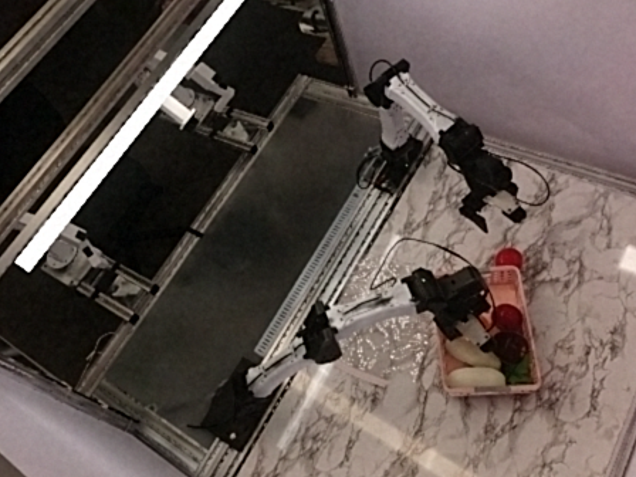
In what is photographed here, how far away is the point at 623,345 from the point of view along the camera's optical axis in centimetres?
150.0

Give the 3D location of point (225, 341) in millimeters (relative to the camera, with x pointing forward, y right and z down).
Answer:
(1744, -258, 280)

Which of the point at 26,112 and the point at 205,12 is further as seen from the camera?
the point at 26,112

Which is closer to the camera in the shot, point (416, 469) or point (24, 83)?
point (416, 469)

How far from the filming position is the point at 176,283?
187.0cm

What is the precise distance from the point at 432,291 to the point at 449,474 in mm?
439

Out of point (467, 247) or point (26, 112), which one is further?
point (26, 112)

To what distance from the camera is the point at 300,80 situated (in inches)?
84.44

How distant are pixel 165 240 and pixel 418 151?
1471mm

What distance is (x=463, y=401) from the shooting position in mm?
1525

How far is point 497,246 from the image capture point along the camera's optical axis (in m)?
1.683

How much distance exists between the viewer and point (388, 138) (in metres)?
1.702

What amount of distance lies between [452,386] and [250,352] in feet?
1.745

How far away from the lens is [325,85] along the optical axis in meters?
2.117

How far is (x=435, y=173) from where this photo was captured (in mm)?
1833

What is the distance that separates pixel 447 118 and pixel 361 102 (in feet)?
2.199

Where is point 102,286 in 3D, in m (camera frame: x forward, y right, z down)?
(2.867, -0.994, 0.217)
